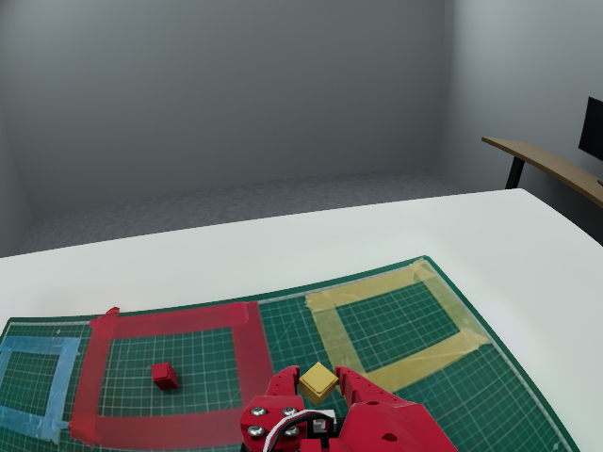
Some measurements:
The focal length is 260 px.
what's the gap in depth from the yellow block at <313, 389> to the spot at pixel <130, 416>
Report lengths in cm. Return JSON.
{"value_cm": 2.3}
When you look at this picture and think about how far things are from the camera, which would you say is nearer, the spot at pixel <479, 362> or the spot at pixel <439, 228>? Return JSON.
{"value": "spot at pixel <479, 362>"}
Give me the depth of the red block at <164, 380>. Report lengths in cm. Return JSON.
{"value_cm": 16.5}
